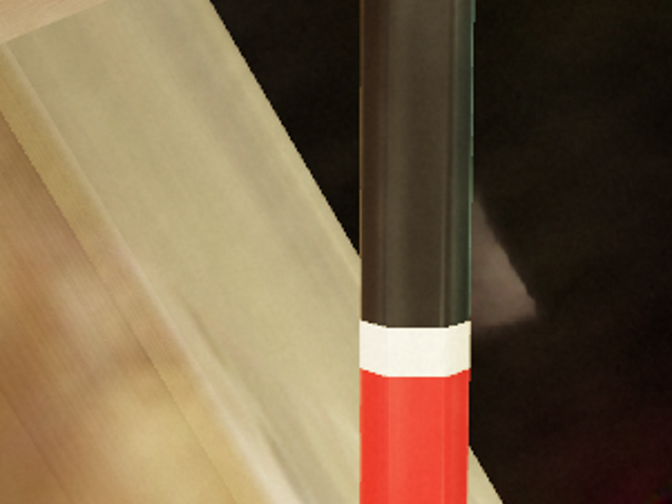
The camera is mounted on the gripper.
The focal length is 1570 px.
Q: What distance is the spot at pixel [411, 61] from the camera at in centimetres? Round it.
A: 9 cm.
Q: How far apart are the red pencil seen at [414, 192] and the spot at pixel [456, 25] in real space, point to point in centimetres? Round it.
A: 1 cm.
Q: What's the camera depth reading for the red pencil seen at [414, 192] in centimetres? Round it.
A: 9 cm.
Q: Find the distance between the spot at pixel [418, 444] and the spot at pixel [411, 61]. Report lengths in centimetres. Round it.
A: 2 cm.
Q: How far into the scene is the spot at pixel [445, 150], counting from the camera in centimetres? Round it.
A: 9 cm.
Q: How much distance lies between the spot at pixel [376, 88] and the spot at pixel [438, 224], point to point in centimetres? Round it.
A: 1 cm.
